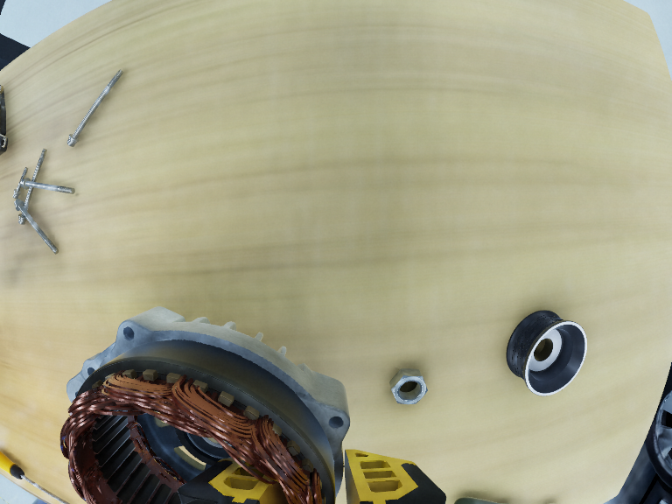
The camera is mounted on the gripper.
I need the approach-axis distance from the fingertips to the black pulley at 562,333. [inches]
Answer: To be level with the black pulley at 562,333, the gripper must still advance 2.3 inches.
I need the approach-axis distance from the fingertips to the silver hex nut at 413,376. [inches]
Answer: To be level with the silver hex nut at 413,376, the gripper must still advance 2.4 inches.
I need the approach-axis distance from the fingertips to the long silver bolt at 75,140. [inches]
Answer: To be level with the long silver bolt at 75,140, the gripper must still advance 2.2 inches.
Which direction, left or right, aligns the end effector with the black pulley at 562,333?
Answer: In this image, the black pulley at 562,333 sits on the gripper's right.
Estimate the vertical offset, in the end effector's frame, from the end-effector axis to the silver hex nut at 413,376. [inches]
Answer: The TCP, moving up or down in the end effector's frame to center on the silver hex nut at 413,376, needs to go 0.7 inches up.
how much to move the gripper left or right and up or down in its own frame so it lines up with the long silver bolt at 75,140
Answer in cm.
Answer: The alignment correction needed for the long silver bolt at 75,140 in the tool frame is 19.3 centimeters to the left and 18.3 centimeters up.
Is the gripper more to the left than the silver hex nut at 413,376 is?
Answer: yes
